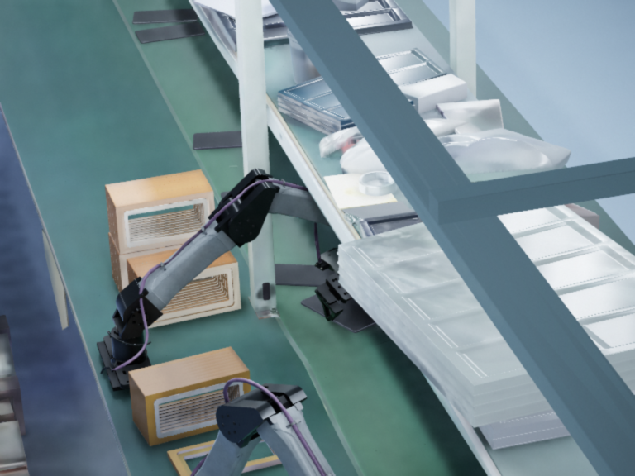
| nearest pick (the dark grey panel at 164,14, the spot at pixel 317,378) | The spot at pixel 317,378. |
| 3D distance between the spot at pixel 255,186 and the pale sheet at 345,186 | 1.1 ft. |
| closer one (the spot at pixel 342,39, the pale upright post at 247,49) | The spot at pixel 342,39. |
